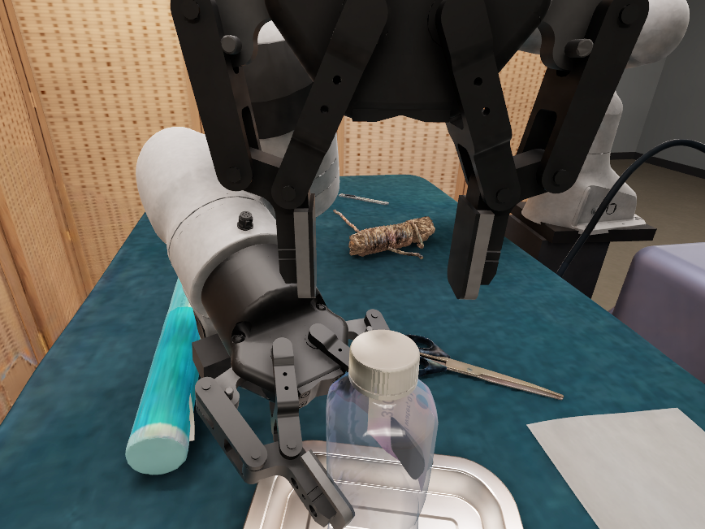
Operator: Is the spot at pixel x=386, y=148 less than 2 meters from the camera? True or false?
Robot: True
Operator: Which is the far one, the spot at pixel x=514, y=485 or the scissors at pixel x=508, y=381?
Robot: The scissors at pixel x=508, y=381
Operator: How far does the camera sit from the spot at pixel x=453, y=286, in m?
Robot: 0.173 meters
